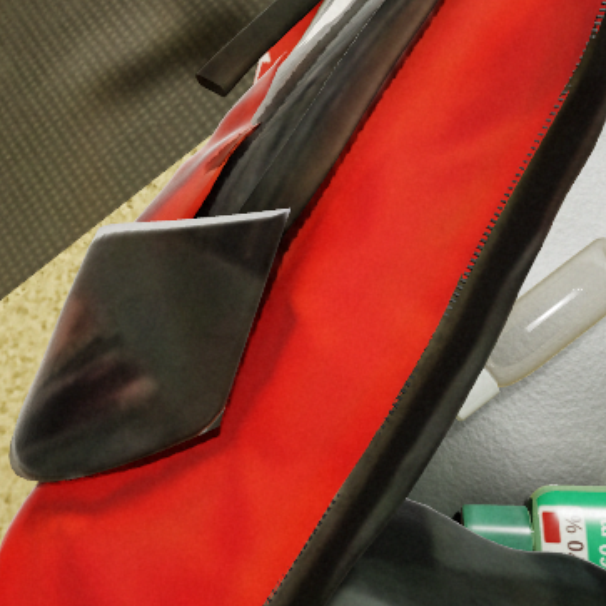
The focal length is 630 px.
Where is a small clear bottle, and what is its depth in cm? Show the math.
Pixel: (561, 303)
Edge pixels: (537, 283), (579, 336)
Size in the image = sqrt((579 - 537)^2 + (336 - 283)^2) = 68 px
Real size: about 2.7 cm
Distance = focal length * real size / size in the image = 630 * 2.7 / 68 = 25.0 cm
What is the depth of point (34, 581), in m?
0.132
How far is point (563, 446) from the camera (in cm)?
27.3
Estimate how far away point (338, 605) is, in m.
0.173
